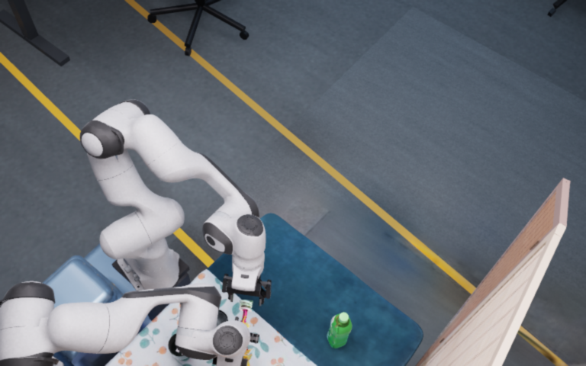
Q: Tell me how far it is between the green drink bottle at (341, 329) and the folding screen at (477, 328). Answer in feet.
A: 1.7
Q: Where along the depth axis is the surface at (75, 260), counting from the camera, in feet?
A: 6.7
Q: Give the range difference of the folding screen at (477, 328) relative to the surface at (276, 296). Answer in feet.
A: -2.1
